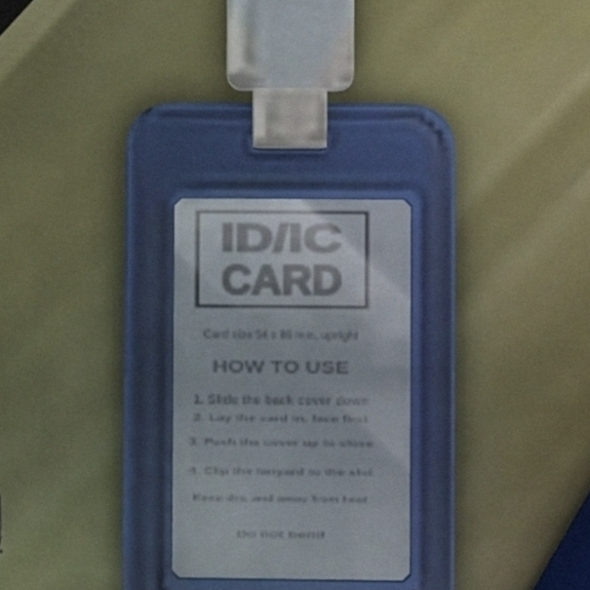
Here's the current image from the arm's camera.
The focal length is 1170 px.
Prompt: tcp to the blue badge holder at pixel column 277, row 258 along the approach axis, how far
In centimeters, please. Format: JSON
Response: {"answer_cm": 4.5}

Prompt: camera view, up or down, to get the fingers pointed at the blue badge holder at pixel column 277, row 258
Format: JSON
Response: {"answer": "up"}

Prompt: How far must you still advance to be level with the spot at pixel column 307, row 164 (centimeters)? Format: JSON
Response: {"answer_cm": 4.8}

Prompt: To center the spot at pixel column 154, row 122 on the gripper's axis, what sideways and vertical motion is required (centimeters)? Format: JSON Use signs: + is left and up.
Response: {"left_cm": 2.9, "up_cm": 5.4}

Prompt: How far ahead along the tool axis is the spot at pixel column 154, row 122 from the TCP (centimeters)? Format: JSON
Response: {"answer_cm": 5.0}

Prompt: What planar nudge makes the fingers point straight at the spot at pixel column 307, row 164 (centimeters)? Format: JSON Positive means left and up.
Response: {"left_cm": -0.3, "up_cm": 4.6}

